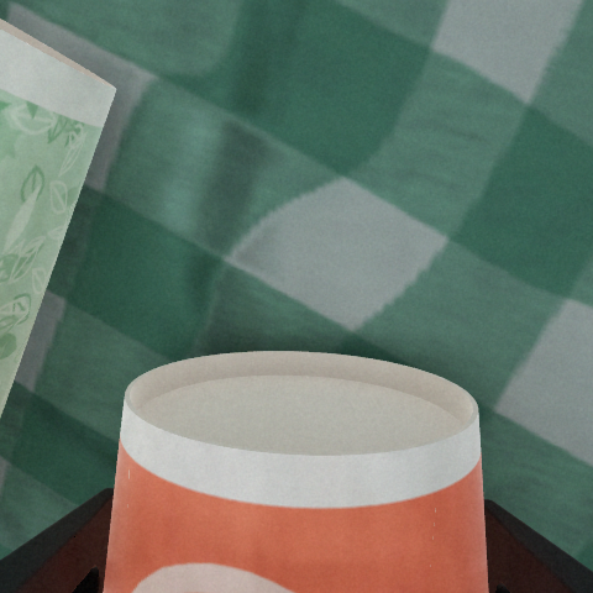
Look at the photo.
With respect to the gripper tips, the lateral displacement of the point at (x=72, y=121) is 4.0 cm left.
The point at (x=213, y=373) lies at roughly 11.7 cm from the camera.
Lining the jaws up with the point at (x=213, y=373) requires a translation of 1.8 cm left and 2.4 cm up.
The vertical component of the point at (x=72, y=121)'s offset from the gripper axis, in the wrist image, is 7.7 cm up.
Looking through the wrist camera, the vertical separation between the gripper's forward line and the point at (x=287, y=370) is 2.2 cm up.
